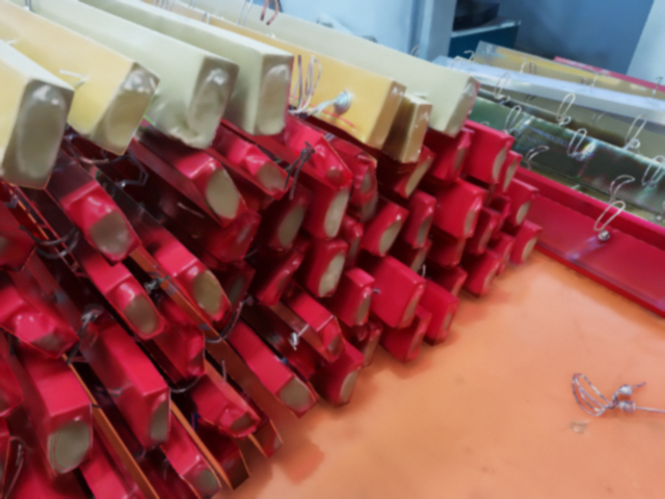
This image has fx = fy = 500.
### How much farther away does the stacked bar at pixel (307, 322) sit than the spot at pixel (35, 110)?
5 inches

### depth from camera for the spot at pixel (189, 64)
8 inches

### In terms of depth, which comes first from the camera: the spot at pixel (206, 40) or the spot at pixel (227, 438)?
the spot at pixel (206, 40)

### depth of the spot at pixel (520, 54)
30 inches

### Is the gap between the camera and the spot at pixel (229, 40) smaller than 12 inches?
yes

